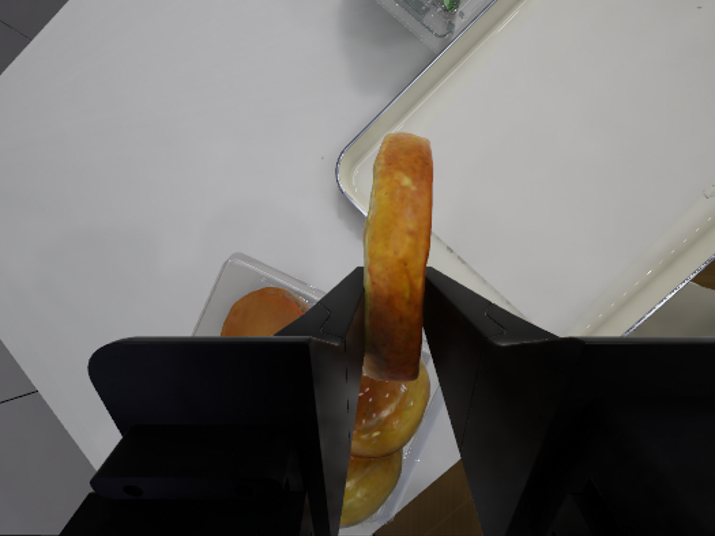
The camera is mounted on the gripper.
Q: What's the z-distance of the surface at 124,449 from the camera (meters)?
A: 0.042
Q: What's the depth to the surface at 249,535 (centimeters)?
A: 3.7
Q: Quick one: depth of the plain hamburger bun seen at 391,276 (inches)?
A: 3.3
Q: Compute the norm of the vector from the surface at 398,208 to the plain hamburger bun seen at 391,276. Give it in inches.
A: 0.7
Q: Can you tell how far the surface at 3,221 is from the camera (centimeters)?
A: 34.0
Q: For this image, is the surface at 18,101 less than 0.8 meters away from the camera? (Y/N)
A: Y
